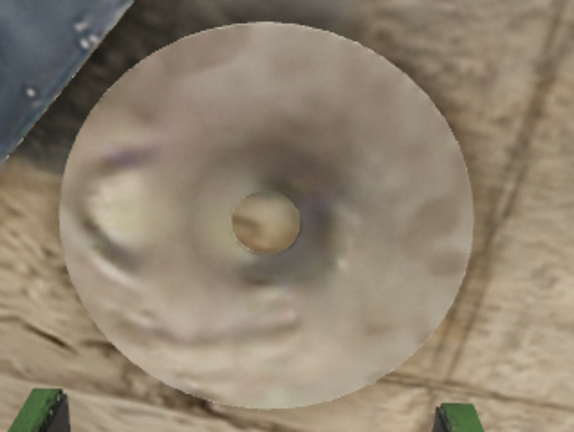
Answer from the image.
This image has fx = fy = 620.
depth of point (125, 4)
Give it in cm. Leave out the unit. 13.0
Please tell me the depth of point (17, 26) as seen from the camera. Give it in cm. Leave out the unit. 13.3
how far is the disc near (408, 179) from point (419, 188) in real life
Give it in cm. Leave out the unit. 0.3
